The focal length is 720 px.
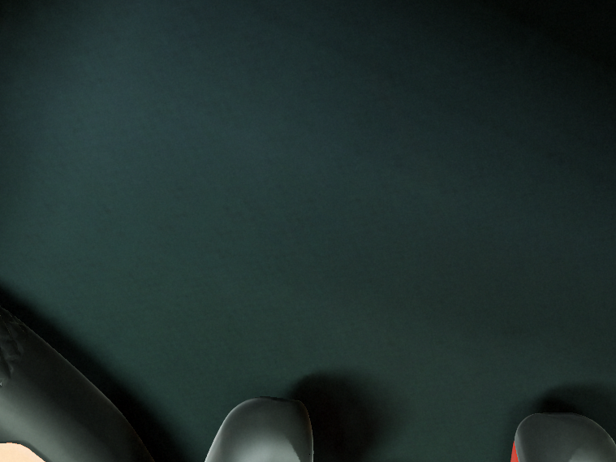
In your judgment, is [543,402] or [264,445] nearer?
[264,445]

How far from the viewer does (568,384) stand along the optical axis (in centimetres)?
9.9

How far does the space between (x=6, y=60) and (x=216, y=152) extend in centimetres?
2.2

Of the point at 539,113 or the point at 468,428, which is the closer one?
the point at 539,113

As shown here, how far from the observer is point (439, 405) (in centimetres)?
10.0

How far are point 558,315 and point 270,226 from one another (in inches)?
1.51

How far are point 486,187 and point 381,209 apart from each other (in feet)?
0.038

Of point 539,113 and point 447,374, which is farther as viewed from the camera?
point 447,374

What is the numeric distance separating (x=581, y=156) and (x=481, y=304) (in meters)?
0.022

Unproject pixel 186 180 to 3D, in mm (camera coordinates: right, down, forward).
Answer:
(-13, -5, 78)

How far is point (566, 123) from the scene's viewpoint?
0.076 m

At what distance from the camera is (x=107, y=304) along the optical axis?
0.088 m

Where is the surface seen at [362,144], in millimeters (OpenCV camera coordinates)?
(6, -9, 77)

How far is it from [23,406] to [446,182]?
0.054 m

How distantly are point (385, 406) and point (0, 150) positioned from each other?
0.197ft

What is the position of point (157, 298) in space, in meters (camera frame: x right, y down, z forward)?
(-0.019, 0.008, 0.088)

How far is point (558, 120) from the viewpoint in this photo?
0.249 feet

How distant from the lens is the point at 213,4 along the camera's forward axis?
68 millimetres

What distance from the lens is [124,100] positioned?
0.073 meters

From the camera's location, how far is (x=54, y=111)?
73 mm

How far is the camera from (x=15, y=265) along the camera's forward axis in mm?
84
